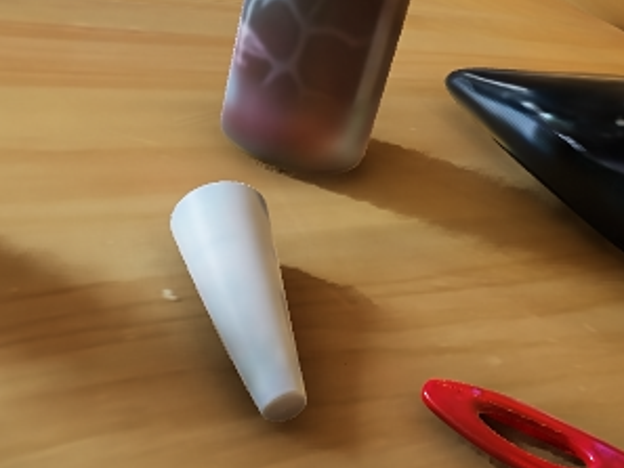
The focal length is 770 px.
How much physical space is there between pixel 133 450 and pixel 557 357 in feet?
0.343

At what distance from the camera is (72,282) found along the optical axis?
171 mm

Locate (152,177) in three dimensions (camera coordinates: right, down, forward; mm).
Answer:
(-44, -16, 216)

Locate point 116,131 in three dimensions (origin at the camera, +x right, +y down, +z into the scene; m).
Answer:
(-0.059, -0.032, 0.234)

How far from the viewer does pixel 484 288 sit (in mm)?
207

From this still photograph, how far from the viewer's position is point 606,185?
0.238 meters

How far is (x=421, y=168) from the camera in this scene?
26.3 centimetres

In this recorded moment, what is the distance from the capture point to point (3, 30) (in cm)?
27.9

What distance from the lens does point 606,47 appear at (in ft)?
1.614

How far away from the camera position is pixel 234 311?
0.157 metres

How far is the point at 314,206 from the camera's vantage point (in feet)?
0.733

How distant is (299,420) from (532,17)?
436mm

